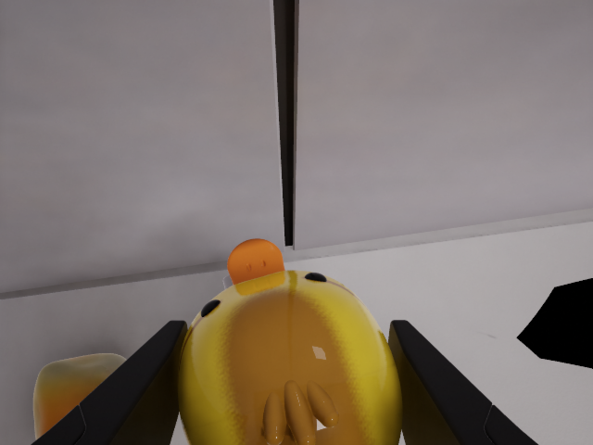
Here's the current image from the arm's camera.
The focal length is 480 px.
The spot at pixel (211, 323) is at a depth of 99 millimeters.
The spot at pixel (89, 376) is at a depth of 189 millimeters.
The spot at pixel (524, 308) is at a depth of 247 millimeters.
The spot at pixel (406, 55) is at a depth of 114 millimeters.
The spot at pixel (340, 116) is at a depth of 136 millimeters.
